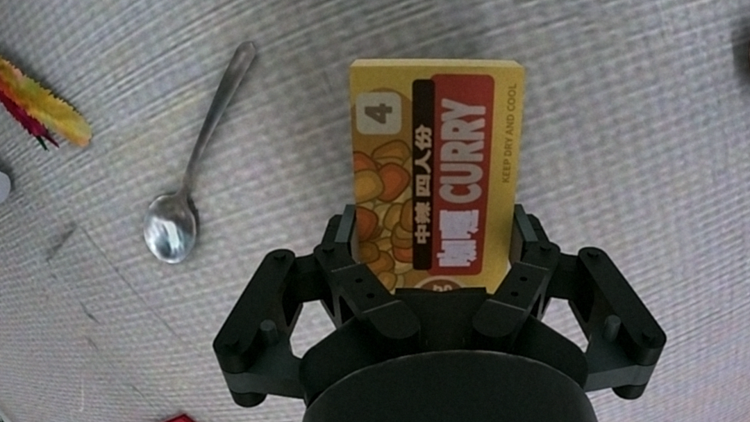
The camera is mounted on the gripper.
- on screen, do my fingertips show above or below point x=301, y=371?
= above
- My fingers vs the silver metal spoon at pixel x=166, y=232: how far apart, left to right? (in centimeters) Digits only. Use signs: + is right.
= -18.5
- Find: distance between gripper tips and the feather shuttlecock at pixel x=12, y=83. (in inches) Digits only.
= 12.3
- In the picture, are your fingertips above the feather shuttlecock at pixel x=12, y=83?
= no
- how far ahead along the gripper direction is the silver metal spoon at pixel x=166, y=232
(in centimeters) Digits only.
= 5.4
